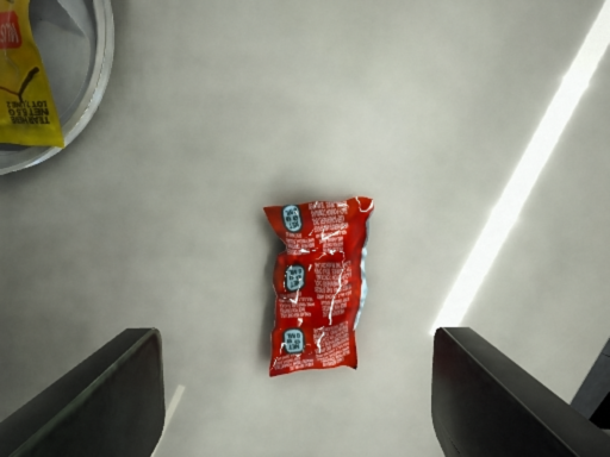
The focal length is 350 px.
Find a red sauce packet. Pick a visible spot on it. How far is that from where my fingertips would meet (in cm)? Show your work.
Where the fingertips would meet: pixel (301, 367), depth ≈ 7.3 cm
Red sauce packet: pixel (319, 317), depth ≈ 12.3 cm
Forward = object depth - fingertip depth = 12.3 - 7.3 = 5.0 cm
Right of the fingertips ≈ 0.6 cm
Down from the fingertips ≈ 0.2 cm
Straight-line distance = √(forward² + right² + down²) = √(5.0² + 0.6² + 0.2²) = 5.0 cm
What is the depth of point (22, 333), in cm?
13.4
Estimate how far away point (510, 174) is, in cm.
12.6
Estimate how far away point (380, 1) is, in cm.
11.8
